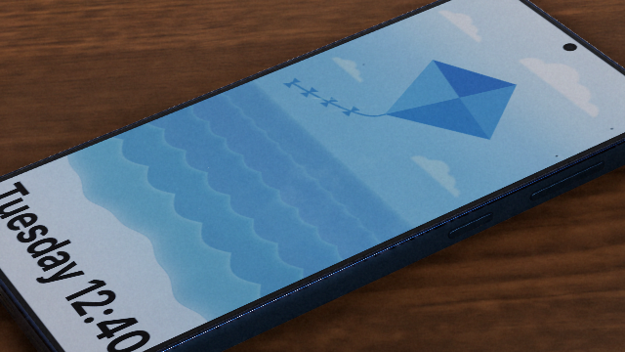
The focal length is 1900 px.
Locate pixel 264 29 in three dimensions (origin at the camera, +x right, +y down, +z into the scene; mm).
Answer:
(-13, -38, 495)

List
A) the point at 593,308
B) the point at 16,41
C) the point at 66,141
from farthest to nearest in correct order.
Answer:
the point at 16,41, the point at 66,141, the point at 593,308

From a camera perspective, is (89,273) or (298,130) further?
(298,130)

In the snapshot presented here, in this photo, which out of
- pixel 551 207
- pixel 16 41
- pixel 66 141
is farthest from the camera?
pixel 16 41

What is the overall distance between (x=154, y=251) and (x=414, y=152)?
6.6 cm

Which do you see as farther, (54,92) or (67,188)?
(54,92)

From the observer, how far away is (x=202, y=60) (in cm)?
48.6

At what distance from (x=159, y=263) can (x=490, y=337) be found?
0.239ft

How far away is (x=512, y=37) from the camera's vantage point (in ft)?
1.545

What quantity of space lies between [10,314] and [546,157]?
12.5 cm

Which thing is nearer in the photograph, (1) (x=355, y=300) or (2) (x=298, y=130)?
(1) (x=355, y=300)

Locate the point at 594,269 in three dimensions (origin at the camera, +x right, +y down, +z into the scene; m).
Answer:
(0.062, 0.020, 0.418)

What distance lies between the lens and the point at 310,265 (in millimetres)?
407

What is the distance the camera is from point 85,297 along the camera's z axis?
0.404 metres

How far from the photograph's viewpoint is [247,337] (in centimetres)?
40.0

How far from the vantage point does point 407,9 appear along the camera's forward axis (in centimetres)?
49.9

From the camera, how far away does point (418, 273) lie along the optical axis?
1.376 ft

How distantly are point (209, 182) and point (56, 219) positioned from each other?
0.036m

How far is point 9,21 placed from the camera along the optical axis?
0.504 m

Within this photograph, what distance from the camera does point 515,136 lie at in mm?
439

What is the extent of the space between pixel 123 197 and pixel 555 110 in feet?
0.337

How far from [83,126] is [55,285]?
69mm

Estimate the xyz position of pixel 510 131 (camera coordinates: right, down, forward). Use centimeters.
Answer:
(4.6, -1.0, 44.0)
